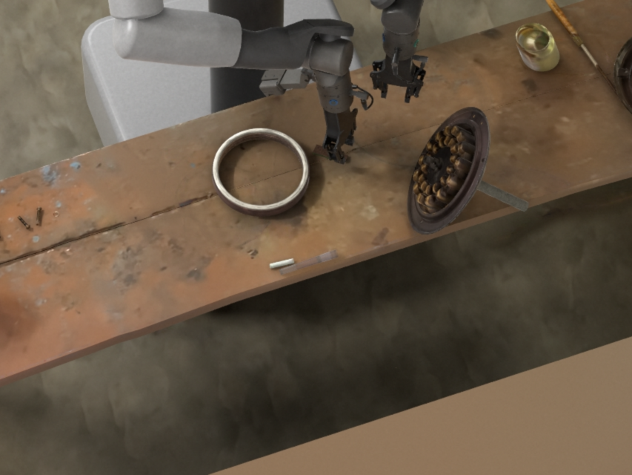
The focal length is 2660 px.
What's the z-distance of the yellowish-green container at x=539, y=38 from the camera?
4.60 metres

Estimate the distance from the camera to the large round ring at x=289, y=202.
4.44 metres

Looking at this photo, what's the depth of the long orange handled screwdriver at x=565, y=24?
4.65 metres

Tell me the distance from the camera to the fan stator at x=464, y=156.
4.33 metres

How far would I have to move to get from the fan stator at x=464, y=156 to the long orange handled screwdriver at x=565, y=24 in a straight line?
0.44 metres

